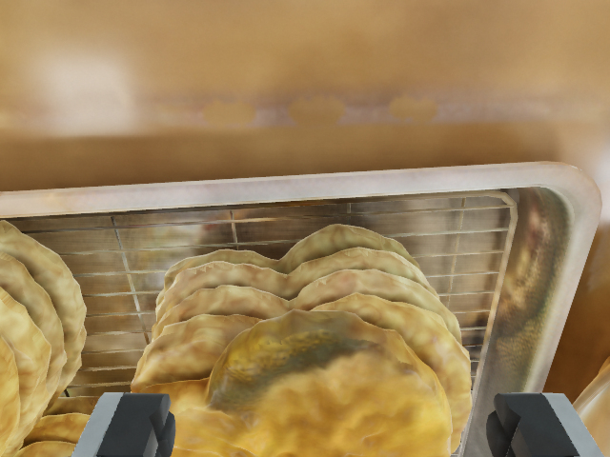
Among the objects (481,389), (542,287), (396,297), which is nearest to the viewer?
(396,297)

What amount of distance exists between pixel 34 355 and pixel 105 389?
103 mm

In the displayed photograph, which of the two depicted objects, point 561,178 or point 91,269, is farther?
point 91,269

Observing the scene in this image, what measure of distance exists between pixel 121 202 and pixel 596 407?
27.6 centimetres

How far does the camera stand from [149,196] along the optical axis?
157 millimetres

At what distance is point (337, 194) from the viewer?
0.161 meters

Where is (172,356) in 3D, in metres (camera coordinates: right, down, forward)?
(-0.044, 0.043, 0.145)

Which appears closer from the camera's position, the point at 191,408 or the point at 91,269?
the point at 191,408

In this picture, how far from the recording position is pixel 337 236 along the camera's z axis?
17.8 centimetres

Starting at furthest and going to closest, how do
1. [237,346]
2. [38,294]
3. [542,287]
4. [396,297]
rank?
[542,287] → [38,294] → [396,297] → [237,346]

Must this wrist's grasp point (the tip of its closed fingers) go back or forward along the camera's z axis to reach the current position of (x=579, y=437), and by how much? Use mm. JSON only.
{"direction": "back", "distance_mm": 17}

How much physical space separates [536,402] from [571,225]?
0.105 m

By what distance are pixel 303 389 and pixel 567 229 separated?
5.01 inches

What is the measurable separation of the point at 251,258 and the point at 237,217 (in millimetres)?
27

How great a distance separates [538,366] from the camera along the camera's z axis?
213mm

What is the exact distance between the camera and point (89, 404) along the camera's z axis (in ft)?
0.760

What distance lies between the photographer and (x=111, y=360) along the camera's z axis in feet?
0.812

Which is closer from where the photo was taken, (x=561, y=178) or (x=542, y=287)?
(x=561, y=178)

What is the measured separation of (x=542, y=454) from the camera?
0.088 metres

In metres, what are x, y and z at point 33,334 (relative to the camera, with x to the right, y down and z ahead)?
(-0.106, 0.042, 0.172)

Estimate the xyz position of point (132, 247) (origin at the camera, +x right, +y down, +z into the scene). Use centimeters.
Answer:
(-8.3, 0.9, 21.1)

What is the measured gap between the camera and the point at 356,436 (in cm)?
14.4

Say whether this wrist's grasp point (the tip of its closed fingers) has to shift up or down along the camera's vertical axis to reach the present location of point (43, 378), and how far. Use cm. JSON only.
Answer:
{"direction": "down", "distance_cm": 1.9}

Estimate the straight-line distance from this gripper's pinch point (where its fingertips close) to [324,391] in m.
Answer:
0.029

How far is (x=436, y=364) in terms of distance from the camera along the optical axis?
5.94 inches

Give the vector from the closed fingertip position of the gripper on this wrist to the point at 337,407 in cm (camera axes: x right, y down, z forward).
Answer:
(0.4, 1.3, 2.9)

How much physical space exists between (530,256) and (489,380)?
0.290 feet
